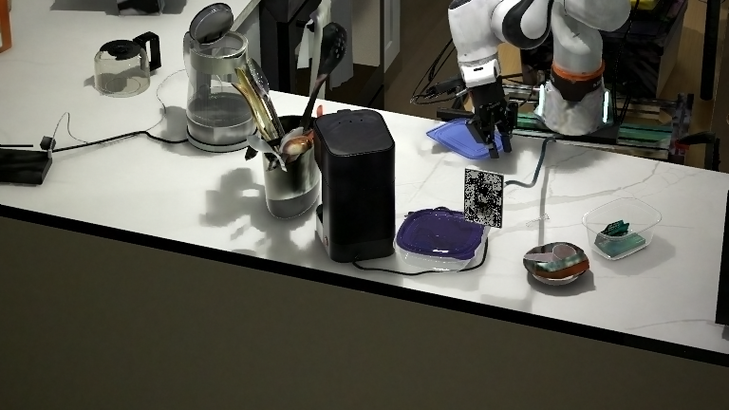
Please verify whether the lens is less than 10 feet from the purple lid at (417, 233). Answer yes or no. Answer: No
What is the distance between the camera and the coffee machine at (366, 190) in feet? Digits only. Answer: 14.6
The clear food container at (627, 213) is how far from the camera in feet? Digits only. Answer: 15.1
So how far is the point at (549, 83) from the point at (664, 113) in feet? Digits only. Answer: 1.0
